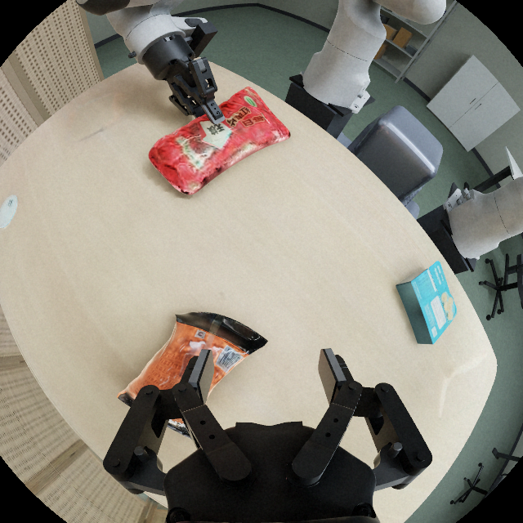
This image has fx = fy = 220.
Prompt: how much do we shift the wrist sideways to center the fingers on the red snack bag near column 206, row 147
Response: Left 8.2 centimeters

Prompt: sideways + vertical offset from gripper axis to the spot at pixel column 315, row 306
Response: Right 7.1 centimeters; down 2.6 centimeters

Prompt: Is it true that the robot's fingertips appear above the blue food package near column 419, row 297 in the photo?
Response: No

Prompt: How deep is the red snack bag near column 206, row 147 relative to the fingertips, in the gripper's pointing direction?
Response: 18.4 centimeters

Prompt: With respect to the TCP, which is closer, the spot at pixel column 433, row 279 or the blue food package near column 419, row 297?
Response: The blue food package

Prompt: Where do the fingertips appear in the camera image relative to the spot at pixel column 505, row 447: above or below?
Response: Above

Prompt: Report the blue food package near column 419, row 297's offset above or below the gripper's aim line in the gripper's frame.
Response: Down 1.9 centimeters

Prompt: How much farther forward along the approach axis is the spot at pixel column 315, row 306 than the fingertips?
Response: 14.5 centimeters

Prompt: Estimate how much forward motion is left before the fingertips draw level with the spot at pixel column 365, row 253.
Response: 19.6 centimeters

